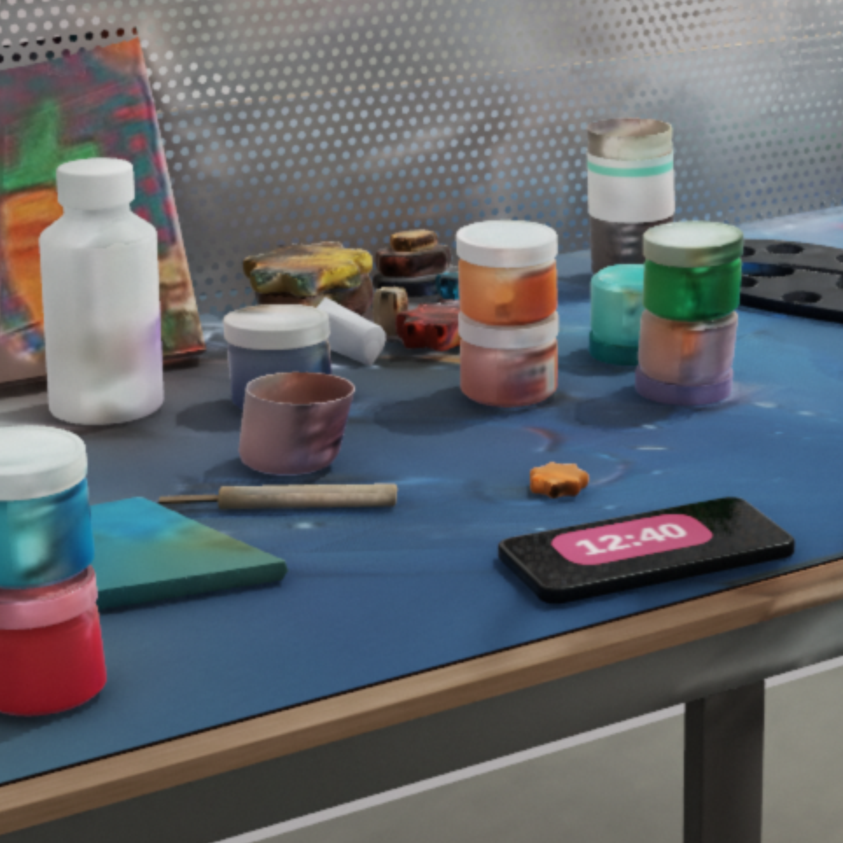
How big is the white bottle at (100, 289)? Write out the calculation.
Actual span ≈ 13.2 cm
Opposite edges: (96, 210), (107, 422)
Span in the image = √((107 − 96)² + (422 − 210)²) = 212 px
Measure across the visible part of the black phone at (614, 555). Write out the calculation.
Actual span ≈ 15.2 cm
Opposite edges: (514, 574), (778, 525)
Span in the image = √((778 − 514)² + (574 − 525)²) = 269 px
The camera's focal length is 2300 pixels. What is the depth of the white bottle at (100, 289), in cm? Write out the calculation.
Distance from the camera = focal length × actual span / span in the image = 2300 × 13.2 / 212 = 143.2 cm
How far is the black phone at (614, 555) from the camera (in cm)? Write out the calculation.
Distance from the camera = focal length × actual span / span in the image = 2300 × 15.2 / 269 = 130.0 cm
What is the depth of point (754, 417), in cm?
145.8
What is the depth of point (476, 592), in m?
1.204
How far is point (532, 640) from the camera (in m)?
1.153
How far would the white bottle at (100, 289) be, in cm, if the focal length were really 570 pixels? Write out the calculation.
Distance from the camera = focal length × actual span / span in the image = 570 × 13.2 / 212 = 35.5 cm
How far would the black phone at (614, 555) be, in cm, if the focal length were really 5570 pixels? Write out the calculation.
Distance from the camera = focal length × actual span / span in the image = 5570 × 15.2 / 269 = 314.7 cm
